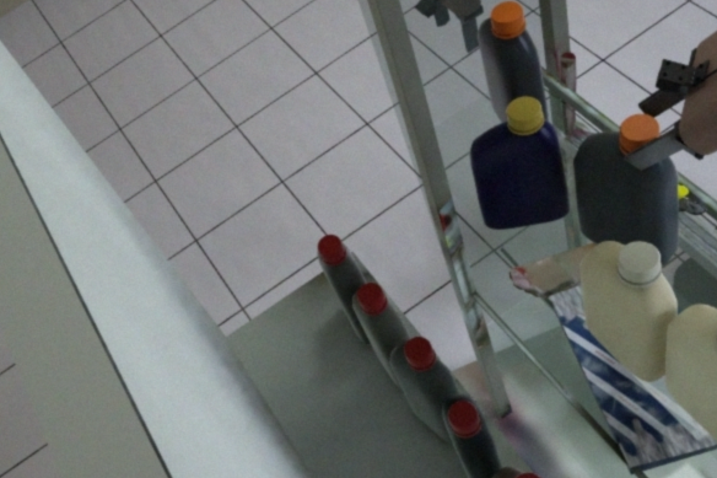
The width across the dark blue bottle near (506, 181) works out to 0.1 m.
